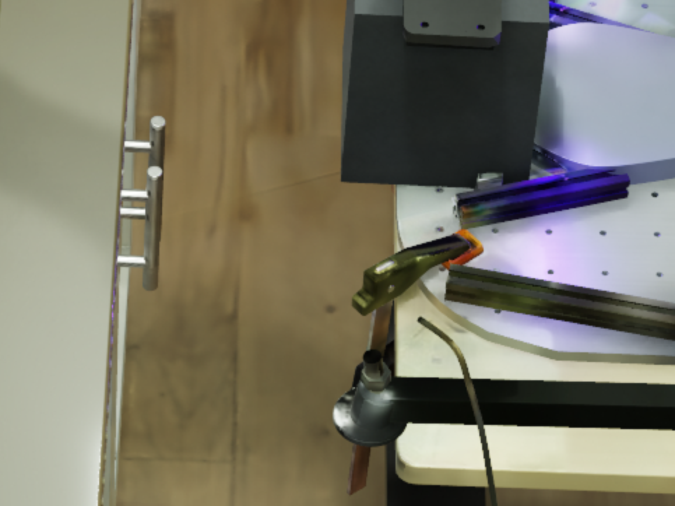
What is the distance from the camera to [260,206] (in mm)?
4264

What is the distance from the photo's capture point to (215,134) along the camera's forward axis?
432.4 centimetres

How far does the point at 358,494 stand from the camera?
4034mm

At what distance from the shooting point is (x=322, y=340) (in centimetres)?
415.5

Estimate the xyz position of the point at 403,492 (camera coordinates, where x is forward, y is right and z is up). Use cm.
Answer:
(375.7, 5.6, -20.5)

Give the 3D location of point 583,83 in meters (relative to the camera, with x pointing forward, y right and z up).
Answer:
(3.340, 0.186, 0.129)

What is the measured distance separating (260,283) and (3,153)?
3.832ft

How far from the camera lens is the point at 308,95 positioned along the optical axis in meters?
4.366

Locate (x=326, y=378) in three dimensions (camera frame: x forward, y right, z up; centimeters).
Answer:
(412.4, -1.0, -11.7)

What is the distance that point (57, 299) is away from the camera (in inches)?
116.48

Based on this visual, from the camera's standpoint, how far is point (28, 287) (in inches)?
116.72

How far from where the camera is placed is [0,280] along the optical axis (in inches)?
116.82

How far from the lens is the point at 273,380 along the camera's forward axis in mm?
4118
